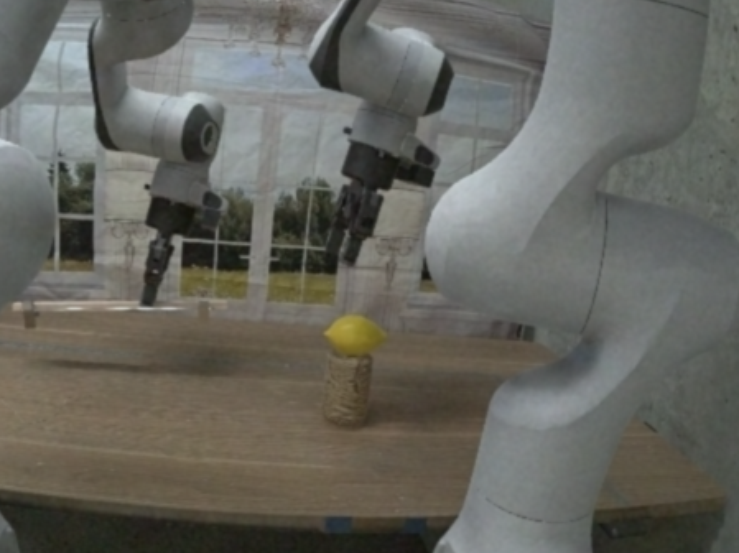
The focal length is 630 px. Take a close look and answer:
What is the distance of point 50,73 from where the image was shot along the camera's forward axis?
3.663 feet

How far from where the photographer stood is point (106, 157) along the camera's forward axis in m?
1.194

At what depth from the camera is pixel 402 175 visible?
0.900 meters

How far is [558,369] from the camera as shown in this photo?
47.2 cm

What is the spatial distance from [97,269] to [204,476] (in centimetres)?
71.8

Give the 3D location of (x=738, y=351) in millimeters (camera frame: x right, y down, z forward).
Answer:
(584, 110, 866)

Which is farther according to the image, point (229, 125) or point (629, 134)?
point (229, 125)

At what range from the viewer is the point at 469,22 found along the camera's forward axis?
51.51 inches

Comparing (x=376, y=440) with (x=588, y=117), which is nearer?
(x=588, y=117)

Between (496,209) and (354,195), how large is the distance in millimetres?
454

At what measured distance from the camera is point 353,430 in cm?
90.2

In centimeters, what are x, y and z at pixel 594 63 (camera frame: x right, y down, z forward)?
(14.4, -13.4, 36.4)

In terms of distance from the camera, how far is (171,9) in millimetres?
631

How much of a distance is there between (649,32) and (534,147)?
111mm

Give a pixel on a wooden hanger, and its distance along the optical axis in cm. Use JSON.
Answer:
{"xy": [32, 308], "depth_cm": 84.4}

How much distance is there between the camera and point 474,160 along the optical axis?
4.561ft

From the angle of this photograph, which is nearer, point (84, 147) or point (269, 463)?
point (269, 463)

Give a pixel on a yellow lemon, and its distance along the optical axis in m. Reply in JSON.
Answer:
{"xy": [366, 333], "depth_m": 0.891}

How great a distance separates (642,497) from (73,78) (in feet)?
4.170
